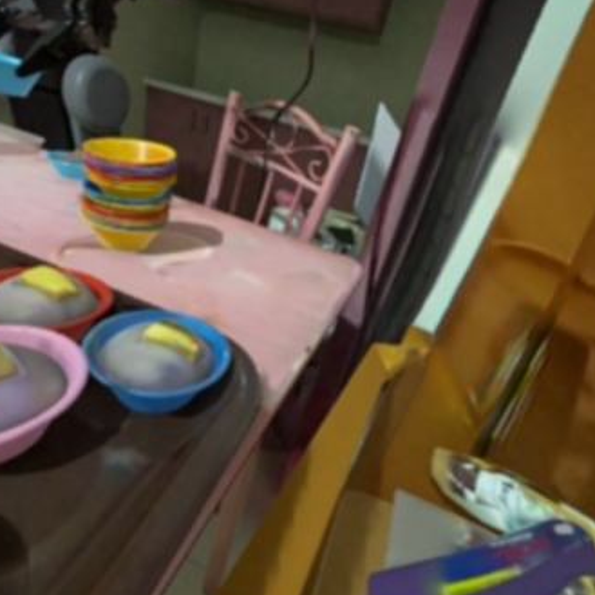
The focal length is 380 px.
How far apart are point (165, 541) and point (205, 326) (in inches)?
4.99

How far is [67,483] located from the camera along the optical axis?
0.154m

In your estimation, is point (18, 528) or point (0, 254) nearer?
point (18, 528)

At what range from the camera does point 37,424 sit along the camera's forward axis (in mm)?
141

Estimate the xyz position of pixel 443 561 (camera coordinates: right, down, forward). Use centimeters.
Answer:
(15.5, 29.6, 42.5)

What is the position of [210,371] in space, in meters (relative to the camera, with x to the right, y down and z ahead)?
(-0.052, 0.042, 0.205)

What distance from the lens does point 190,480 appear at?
14.7 cm

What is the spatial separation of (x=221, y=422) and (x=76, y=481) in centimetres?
6.3

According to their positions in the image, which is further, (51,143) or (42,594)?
(51,143)

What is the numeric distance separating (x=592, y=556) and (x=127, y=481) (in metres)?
0.557

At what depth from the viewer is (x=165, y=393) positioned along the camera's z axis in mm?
173

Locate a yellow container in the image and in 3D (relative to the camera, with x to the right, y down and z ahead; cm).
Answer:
[129, 149], at (-17.1, -14.3, 36.4)

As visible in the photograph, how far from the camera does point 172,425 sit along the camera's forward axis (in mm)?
193

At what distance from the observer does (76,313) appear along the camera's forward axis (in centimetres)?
21.2

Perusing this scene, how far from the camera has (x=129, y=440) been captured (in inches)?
7.06

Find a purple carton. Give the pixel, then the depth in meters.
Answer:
[528, 579], 0.426 meters

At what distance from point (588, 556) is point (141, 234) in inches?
24.26

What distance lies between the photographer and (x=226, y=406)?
18.6cm

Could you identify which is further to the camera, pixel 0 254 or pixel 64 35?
pixel 64 35
